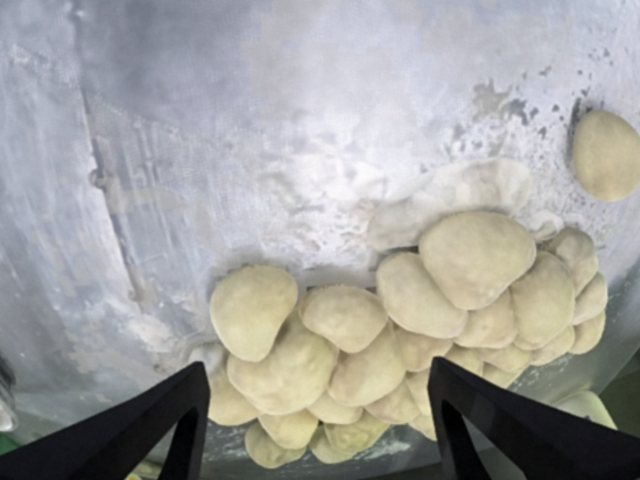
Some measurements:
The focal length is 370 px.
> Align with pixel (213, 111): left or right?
left
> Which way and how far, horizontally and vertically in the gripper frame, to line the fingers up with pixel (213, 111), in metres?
left 0.051, up 0.083
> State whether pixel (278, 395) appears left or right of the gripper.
left
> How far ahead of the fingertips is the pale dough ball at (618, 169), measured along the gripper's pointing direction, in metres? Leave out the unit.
0.100
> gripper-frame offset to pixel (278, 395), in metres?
left 0.028, down 0.101, forward 0.099
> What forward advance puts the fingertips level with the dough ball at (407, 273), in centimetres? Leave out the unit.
11.3
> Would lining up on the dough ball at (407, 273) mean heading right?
Yes.
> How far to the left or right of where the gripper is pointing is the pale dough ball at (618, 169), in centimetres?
right 20.0
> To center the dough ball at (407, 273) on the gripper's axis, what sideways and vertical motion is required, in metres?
right 0.057, down 0.016
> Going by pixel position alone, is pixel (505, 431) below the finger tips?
Yes.
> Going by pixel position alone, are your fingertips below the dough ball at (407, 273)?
Yes.
